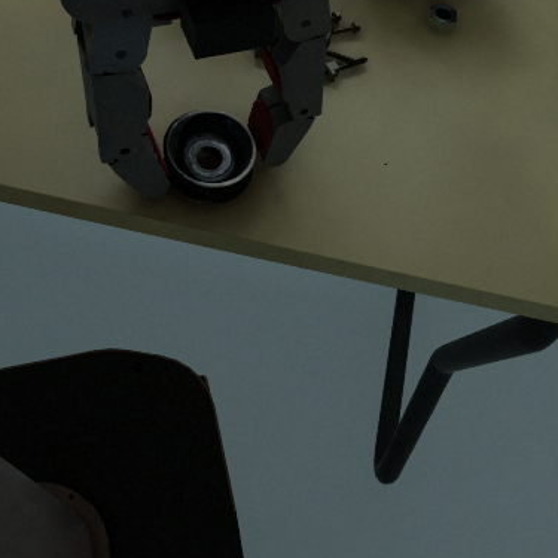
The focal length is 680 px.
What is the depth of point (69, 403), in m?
0.885
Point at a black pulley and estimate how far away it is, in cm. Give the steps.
Pixel: (197, 143)
Endpoints: (209, 108), (209, 203)
Size in the image = 203 − 108 = 95 px
Actual size ≈ 6.6 cm
Distance = focal length × actual size ÷ size in the image = 680 × 6.6 ÷ 95 = 47.2 cm
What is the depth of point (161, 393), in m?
0.915
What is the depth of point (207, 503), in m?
0.860
